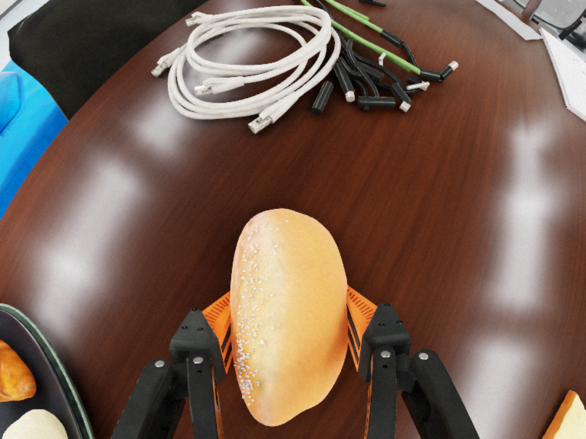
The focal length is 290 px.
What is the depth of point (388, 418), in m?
0.08
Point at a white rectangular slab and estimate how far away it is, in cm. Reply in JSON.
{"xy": [566, 62], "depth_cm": 33.9}
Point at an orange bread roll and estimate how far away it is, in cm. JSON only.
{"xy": [287, 348], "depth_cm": 13.3}
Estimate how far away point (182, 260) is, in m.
0.22
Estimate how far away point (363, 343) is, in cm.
13.4
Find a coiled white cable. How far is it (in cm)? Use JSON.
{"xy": [262, 19], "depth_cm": 30.3}
